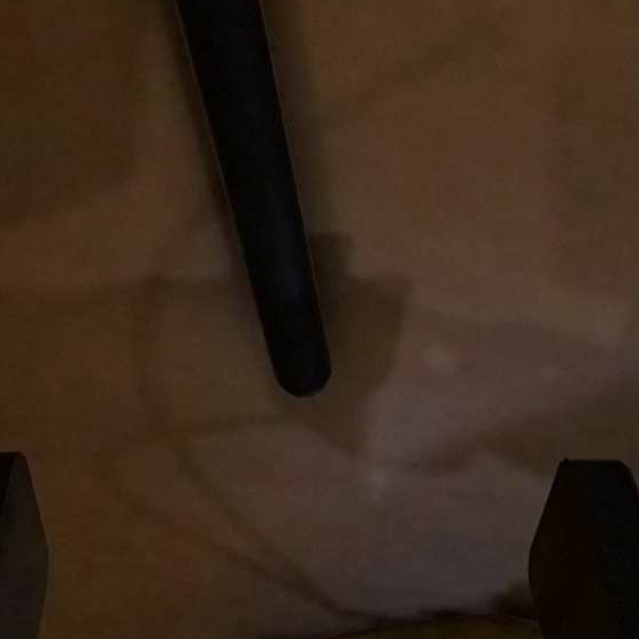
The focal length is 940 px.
From where the camera stands, is the point at (363,563) or the point at (532,41) closer? the point at (532,41)
the point at (218,392) vs the black pen near (244,61), which is further away the point at (218,392)
How far from the camera would you say the point at (291,91) is? around 14.3 cm
Can you see whether the point at (362,479) or the point at (615,251) is farther from the camera? the point at (362,479)
How far does the point at (271,337) lie from the point of view of this shot? around 16.1 cm
Distance, the black pen near (244,61) to the point at (363,563)? around 16.3 cm
